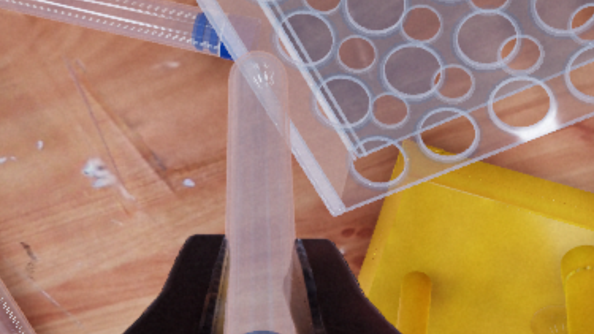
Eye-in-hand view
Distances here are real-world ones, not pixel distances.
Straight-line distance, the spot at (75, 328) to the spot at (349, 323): 24 centimeters.
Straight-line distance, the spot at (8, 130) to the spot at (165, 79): 6 centimeters.
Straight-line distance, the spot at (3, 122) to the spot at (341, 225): 11 centimeters.
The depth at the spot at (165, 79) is 30 centimeters.
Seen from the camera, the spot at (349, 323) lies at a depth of 14 centimeters.
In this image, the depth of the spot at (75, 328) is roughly 36 centimeters.
